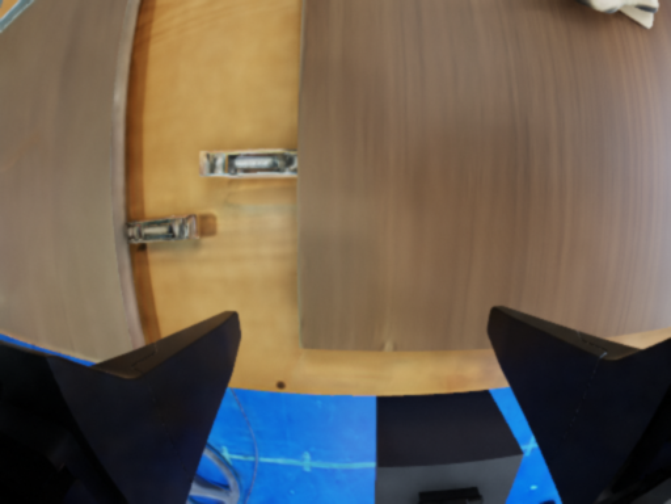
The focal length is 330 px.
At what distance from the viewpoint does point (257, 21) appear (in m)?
0.203

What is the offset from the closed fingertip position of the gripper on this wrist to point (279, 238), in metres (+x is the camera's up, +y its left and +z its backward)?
(0.034, 0.049, -0.118)

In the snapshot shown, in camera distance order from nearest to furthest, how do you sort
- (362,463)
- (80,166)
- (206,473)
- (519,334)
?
(519,334) → (80,166) → (362,463) → (206,473)

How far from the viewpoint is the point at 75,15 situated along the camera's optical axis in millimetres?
188

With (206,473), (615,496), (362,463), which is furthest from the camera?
(206,473)

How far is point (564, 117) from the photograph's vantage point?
0.541 feet

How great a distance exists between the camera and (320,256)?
0.624 ft

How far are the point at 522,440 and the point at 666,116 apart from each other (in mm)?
1096

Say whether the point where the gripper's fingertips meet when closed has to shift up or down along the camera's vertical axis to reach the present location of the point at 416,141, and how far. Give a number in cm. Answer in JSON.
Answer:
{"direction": "up", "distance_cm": 8.8}

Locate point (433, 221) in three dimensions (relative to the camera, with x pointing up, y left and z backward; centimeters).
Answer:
(1.8, -5.6, -18.2)

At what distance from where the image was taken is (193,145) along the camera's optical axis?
222 mm

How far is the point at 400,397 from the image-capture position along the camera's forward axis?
14.25 inches

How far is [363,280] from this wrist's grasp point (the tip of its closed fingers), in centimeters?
8.4

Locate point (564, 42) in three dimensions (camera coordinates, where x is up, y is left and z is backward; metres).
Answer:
(0.145, -0.159, -0.156)

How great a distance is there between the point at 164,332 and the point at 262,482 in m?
1.094

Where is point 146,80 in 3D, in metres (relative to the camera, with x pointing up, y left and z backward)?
(0.145, 0.160, -0.219)

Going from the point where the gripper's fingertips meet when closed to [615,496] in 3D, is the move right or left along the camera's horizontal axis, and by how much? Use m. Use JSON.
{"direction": "right", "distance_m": 0.036}

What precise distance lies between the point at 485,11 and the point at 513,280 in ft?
0.581

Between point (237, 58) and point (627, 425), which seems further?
point (237, 58)

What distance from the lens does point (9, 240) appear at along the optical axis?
236 millimetres

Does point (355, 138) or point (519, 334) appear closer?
point (519, 334)

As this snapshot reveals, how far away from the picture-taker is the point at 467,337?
0.190 meters

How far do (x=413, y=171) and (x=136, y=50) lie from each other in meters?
0.261

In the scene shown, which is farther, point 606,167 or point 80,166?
point 80,166

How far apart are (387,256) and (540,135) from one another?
12.5 cm

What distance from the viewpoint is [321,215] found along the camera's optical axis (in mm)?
187

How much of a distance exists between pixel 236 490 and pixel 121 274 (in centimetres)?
119.2
